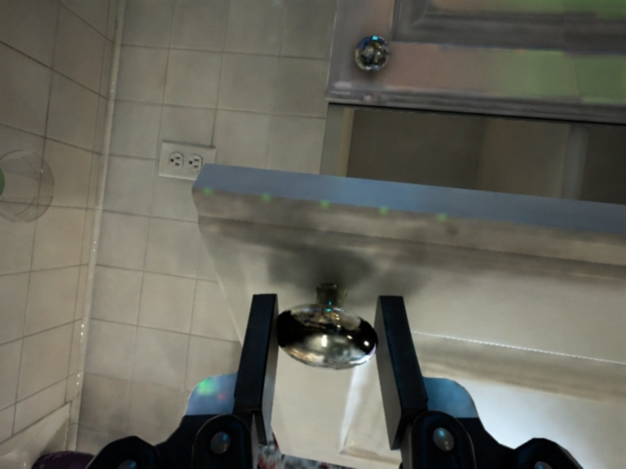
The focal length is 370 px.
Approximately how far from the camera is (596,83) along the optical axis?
13.77 inches

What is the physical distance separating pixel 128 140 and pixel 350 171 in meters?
0.450

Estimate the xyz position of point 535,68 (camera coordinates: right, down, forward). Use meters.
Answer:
(0.215, -0.161, 0.356)

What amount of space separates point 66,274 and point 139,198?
19.4 cm

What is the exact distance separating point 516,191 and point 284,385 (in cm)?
42.2

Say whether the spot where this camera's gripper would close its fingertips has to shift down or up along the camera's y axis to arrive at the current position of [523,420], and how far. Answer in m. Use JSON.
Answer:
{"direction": "down", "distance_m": 0.070}

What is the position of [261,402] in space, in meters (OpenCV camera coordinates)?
(-0.012, 0.040, 0.086)

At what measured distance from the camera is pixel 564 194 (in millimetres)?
378

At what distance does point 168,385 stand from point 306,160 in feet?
1.716

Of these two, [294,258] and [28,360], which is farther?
[28,360]

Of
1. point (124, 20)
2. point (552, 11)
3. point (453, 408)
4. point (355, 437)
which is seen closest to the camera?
point (453, 408)

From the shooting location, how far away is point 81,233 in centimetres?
71.6

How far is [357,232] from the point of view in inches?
4.26

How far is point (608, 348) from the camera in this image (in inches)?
4.93

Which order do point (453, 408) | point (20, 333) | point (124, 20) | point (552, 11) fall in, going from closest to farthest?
point (453, 408) < point (552, 11) < point (20, 333) < point (124, 20)

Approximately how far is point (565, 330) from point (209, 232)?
0.396 feet

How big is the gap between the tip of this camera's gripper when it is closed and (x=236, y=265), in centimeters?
3.4

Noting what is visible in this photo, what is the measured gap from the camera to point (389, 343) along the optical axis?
99 mm

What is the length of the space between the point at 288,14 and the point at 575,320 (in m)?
0.747

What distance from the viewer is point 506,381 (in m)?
0.161

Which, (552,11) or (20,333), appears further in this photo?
(20,333)

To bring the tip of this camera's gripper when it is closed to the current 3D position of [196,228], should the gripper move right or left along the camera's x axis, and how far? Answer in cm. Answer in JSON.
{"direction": "left", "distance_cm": 23.3}

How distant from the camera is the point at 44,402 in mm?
677

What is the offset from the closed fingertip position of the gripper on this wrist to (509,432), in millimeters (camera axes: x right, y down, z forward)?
(108, 87, 88)

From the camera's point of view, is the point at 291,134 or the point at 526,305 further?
the point at 291,134

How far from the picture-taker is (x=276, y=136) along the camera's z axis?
2.313 feet

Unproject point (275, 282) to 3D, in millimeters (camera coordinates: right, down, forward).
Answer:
(-13, 17, 130)
